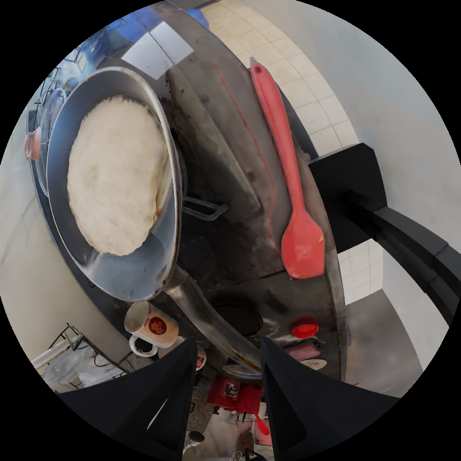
gripper centering move for the red spatula at <295, 239> ... 8cm right, 4cm up
TCP advance needed to reach the cooked food at <113, 155> ... 6cm
pixel <209, 117> left-right offset from the gripper axis ... 2cm left
pixel <143, 284> lateral position vs fingertips ... 9cm left
